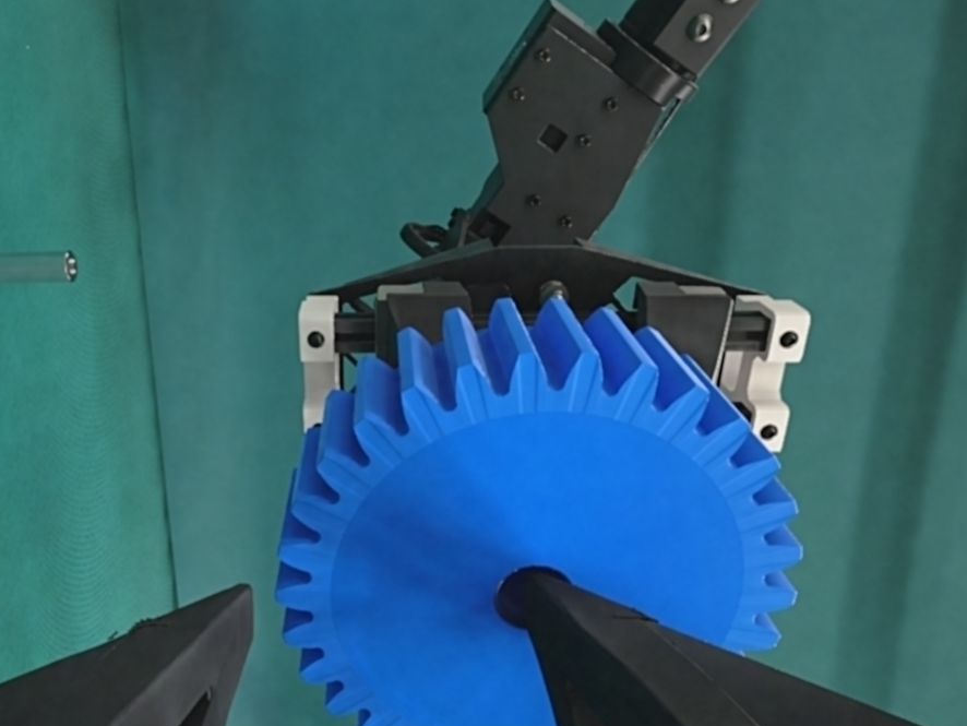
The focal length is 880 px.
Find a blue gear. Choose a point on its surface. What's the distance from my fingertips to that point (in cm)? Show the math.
Where the fingertips would meet: at (390, 605), depth ≈ 16.2 cm
Blue gear: at (401, 561), depth ≈ 16.2 cm
Forward = object depth − fingertip depth = 16.2 − 16.2 = 0.0 cm
Right of the fingertips ≈ 0.2 cm
Down from the fingertips ≈ -0.8 cm
Distance = √(forward² + right² + down²) = √(0.0² + 0.2² + (-0.8)²) = 0.8 cm
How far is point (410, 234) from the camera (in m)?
0.369
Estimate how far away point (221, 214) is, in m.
0.613
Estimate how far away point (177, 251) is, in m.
0.608
